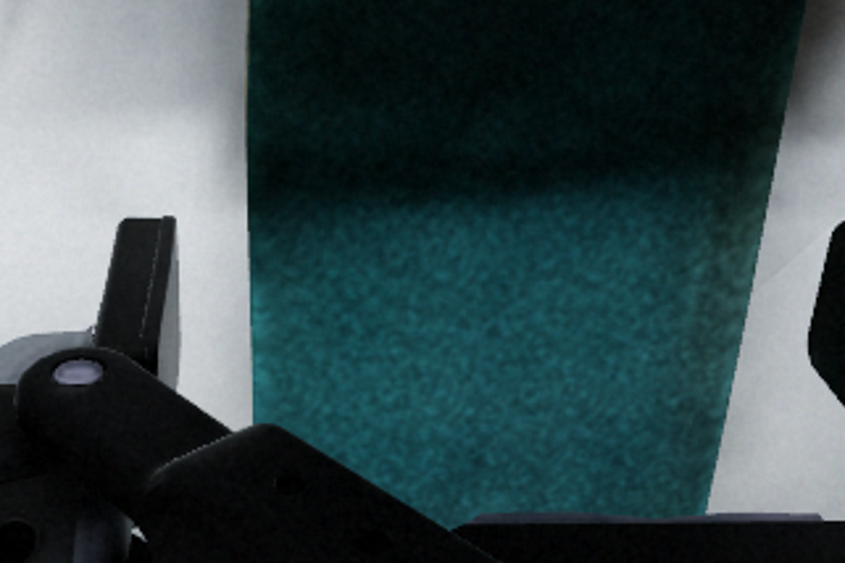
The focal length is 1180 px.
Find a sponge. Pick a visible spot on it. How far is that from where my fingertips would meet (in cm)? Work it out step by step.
Where the fingertips would meet: pixel (483, 241), depth ~ 17.1 cm
Sponge: pixel (477, 122), depth ~ 15.4 cm
Ahead = object depth - fingertip depth = 15.4 - 17.1 = -1.7 cm
Right of the fingertips ~ -0.4 cm
Down from the fingertips ~ -1.6 cm
Straight-line distance = sqrt(ahead**2 + right**2 + down**2) = sqrt((-1.7)**2 + (-0.4)**2 + (-1.6)**2) = 2.4 cm
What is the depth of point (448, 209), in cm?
15.9
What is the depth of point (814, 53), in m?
0.17
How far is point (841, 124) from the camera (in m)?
0.18
